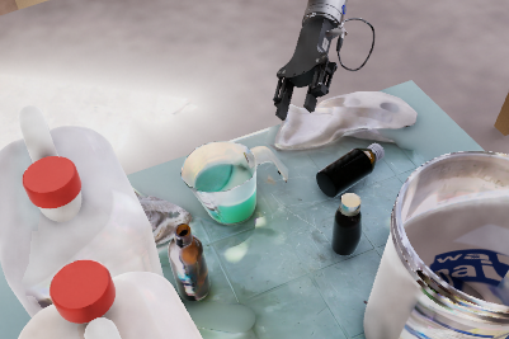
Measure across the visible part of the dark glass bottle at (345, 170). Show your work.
Actual size: about 10.6 cm
Opposite edges: (319, 188), (374, 153)
Size in the image = sqrt((374 - 319)^2 + (188 - 153)^2) = 65 px
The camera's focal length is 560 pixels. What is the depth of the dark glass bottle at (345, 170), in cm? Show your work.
Depth = focal length * actual size / size in the image = 560 * 10.6 / 65 = 91.3 cm
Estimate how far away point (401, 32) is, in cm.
244.9
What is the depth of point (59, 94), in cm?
221.1
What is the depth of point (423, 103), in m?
1.03
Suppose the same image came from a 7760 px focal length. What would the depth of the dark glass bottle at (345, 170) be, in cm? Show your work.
Depth = focal length * actual size / size in the image = 7760 * 10.6 / 65 = 1265.5 cm
